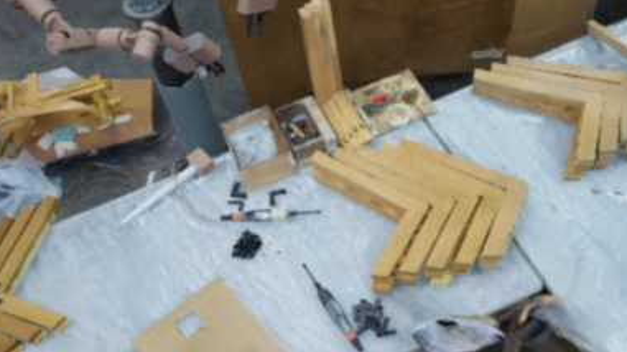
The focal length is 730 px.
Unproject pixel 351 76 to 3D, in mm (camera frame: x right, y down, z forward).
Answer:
(183, -481, 3532)

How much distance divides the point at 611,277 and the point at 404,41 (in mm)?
1610

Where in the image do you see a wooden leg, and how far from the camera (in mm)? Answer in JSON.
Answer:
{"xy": [321, 56], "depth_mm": 2560}

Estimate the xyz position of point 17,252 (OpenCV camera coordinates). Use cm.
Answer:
(-102.2, 26.4, 251.2)

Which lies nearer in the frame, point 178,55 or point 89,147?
point 178,55

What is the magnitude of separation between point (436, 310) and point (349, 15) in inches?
59.49

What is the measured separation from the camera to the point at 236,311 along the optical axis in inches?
91.07

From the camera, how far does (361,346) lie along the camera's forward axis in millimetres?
2166

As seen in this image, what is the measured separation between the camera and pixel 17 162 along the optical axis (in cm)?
368.3

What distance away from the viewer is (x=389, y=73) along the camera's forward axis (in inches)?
141.13

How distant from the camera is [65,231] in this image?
102.69 inches

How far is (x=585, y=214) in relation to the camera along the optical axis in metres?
2.375

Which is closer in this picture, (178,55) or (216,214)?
(178,55)

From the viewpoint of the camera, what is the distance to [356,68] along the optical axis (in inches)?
137.67

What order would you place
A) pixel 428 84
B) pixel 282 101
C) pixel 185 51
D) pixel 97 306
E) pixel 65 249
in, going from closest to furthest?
pixel 185 51, pixel 97 306, pixel 65 249, pixel 282 101, pixel 428 84

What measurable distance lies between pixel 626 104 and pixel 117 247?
180.7 centimetres

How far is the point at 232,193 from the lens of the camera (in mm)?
2592

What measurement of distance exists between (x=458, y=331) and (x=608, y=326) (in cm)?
43.7
